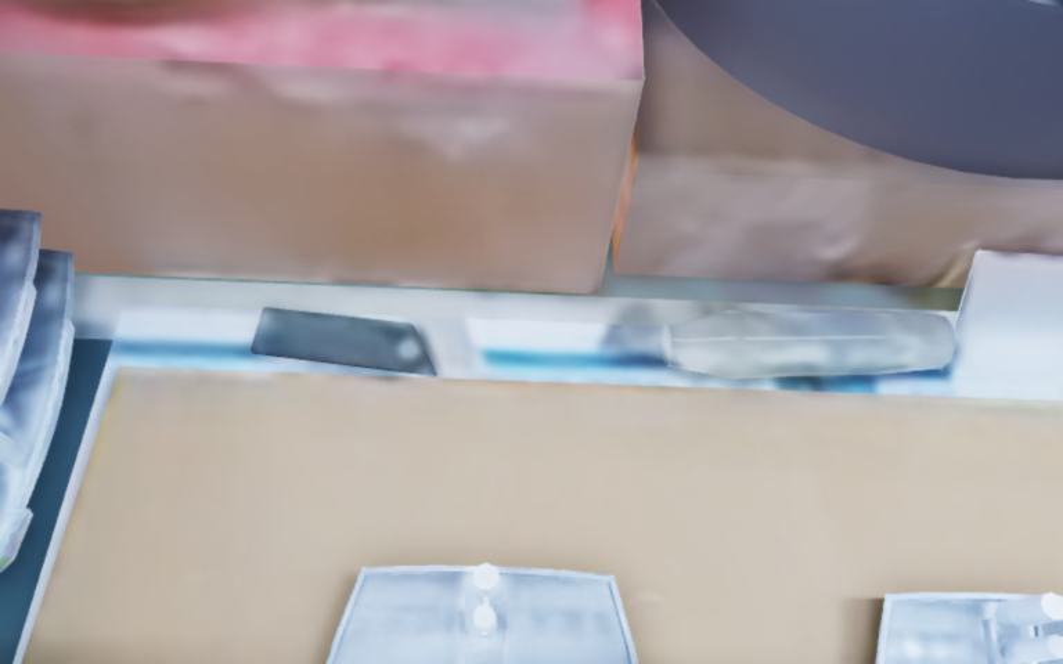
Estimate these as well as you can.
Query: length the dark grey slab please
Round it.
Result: ~5 centimeters
